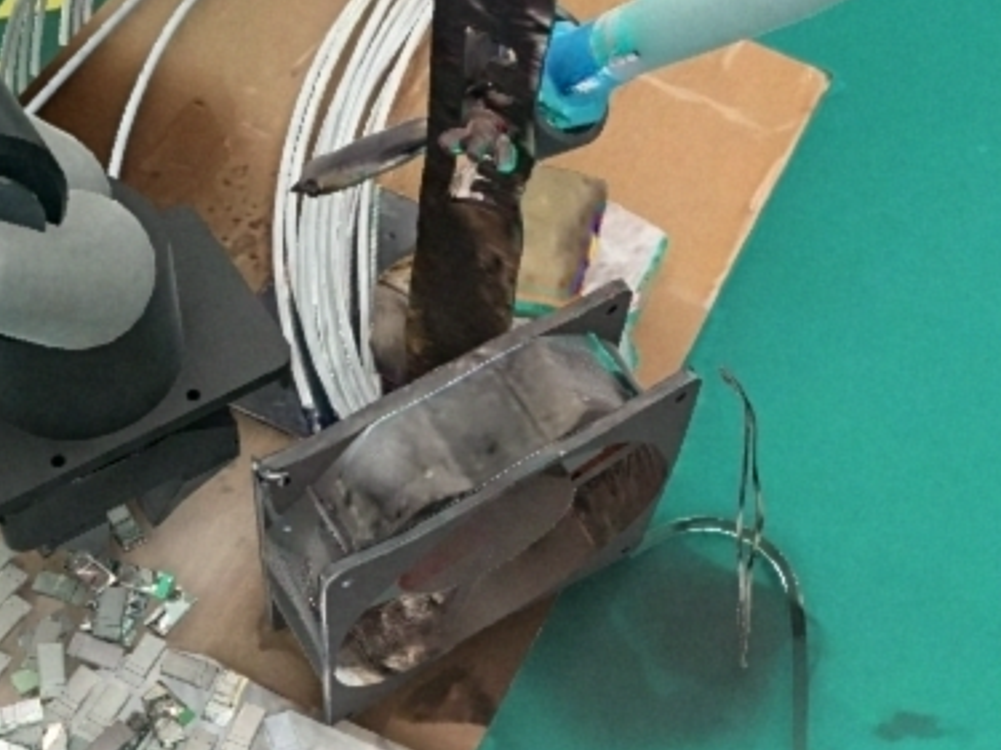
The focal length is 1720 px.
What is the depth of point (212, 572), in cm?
55.5
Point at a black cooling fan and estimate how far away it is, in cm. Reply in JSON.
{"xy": [428, 492], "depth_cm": 44.8}
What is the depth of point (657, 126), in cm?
67.3
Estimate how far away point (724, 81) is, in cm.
68.9
